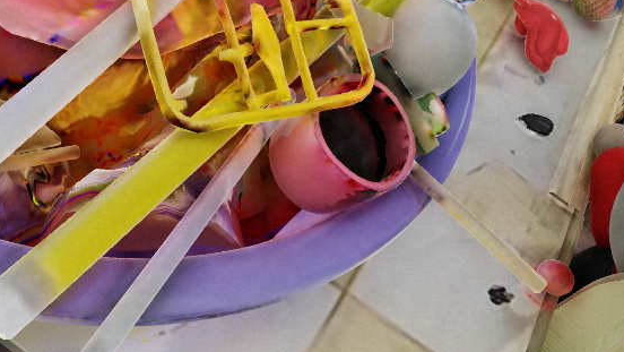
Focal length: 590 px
distance from camera to the red toy at x=553, y=33? [centimeters] Tell me briefly.

About 48.5 centimetres.

What's the z-distance of the long yellow stick at x=48, y=278 from the camera? [centimeters] Tell me briefly.

Its depth is about 17.1 centimetres.

Depth reading at the point at x=214, y=65? [centimeters] Tell me briefly.

Close to 21.9 centimetres.

Which is the more faraway one, the point at x=92, y=95 or the point at x=580, y=275? Tell me briefly.

It's the point at x=580, y=275.

I need to know if the point at x=388, y=79 is closer than 10 centimetres to the camera. (Y/N)

N.

I'd like the distance from the camera to the point at x=397, y=91. [centimeters] Tell me briefly.

It's roughly 25.3 centimetres from the lens.

What's the depth to the point at x=392, y=125? [centimeters] Tell me briefly.

It's roughly 25.4 centimetres from the lens.

What's the 3D distance the red toy at x=553, y=33 to the long yellow stick at x=48, y=278? [centimeters] Tell me briefly.

Looks like 44.4 centimetres.

